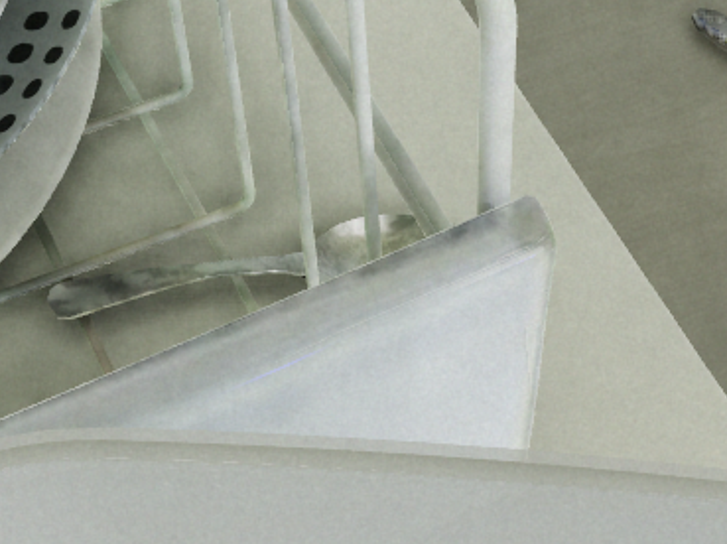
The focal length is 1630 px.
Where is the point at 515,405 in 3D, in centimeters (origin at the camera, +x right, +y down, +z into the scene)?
(3.2, 2.8, 34.1)

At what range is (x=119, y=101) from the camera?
48.8 cm

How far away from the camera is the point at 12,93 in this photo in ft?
1.379

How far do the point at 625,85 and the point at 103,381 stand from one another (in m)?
0.431

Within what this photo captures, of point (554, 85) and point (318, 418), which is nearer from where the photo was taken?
point (318, 418)

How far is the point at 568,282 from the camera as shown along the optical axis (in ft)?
1.479

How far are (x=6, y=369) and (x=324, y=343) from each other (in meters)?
0.173

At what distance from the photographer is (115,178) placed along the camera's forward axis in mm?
472

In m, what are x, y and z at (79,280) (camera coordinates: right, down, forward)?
(-0.075, 0.002, 0.440)

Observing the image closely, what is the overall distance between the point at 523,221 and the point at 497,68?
0.038 meters

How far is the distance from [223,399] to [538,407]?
16.2cm

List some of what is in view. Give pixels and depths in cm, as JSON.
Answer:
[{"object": "spoon", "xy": [71, 296], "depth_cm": 43.7}]

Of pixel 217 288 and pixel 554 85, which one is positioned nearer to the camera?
pixel 217 288

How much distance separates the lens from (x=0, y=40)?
0.435m

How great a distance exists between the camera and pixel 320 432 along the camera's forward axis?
1.016ft

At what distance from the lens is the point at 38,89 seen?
41.8cm

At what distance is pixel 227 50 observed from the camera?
0.407 meters
